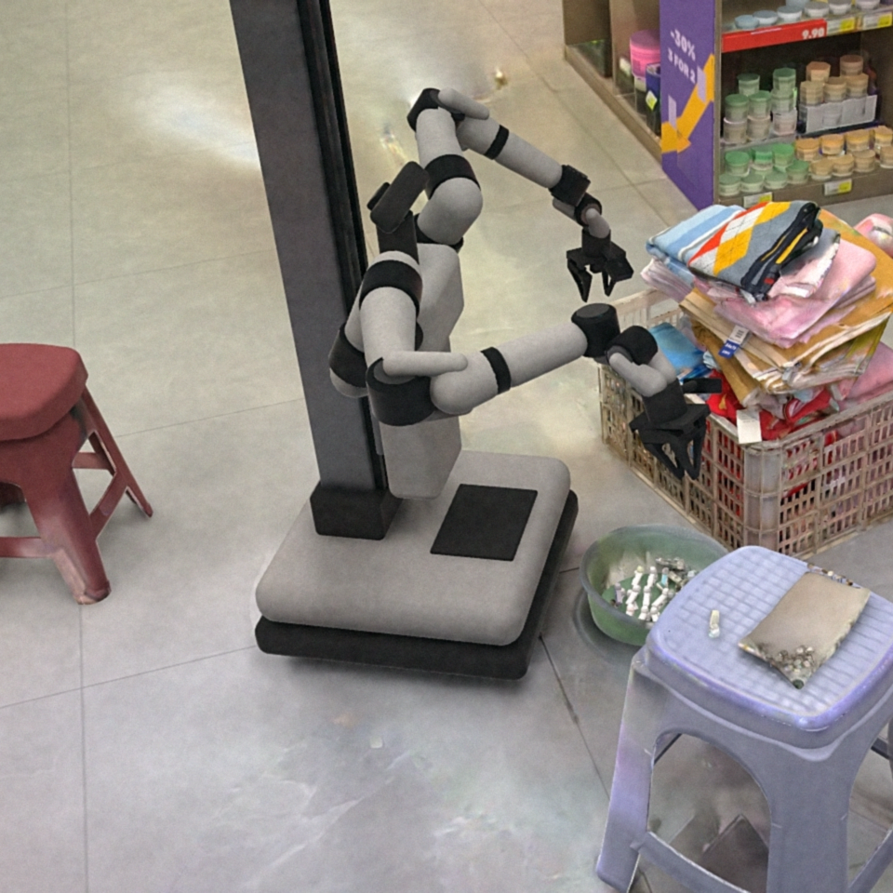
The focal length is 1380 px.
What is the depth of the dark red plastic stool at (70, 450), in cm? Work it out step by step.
Actual size ~ 45.6 cm
Edge pixels: (70, 348), (70, 589)
Size in the image = 589 - 348 = 241 px
Depth = focal length * actual size / size in the image = 1380 * 45.6 / 241 = 261.1 cm
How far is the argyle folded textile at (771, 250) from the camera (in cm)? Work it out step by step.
Actual size ~ 24.5 cm
Edge pixels: (695, 253), (838, 249)
Size in the image = sqrt((838 - 695)**2 + (253 - 249)**2) = 143 px
Depth = focal length * actual size / size in the image = 1380 * 24.5 / 143 = 236.4 cm
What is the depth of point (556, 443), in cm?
300.2
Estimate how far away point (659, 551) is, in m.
2.620
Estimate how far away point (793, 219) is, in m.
2.347
